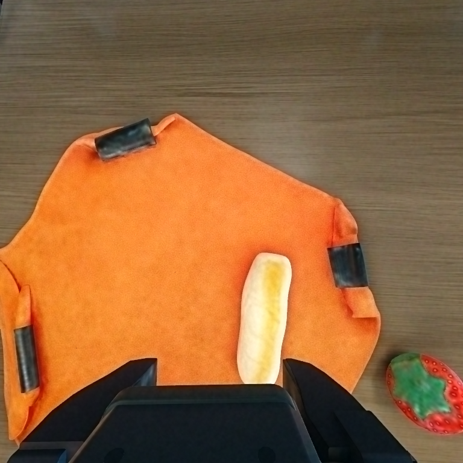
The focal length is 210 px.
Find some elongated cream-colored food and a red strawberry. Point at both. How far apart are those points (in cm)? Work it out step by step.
Elongated cream-colored food: at (270, 274), depth ≈ 14.9 cm
Red strawberry: at (430, 386), depth ≈ 13.0 cm
Gap in the image plane ≈ 11.4 cm
Depth gap = 14.9 - 13.0 = 1.9 cm
Straight-line distance = √(gap in the image plane² + depth gap²) = √(11.4² + 1.9²) = 11.6 cm
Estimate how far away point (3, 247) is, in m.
0.186
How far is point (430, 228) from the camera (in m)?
0.171
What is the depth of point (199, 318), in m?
0.169
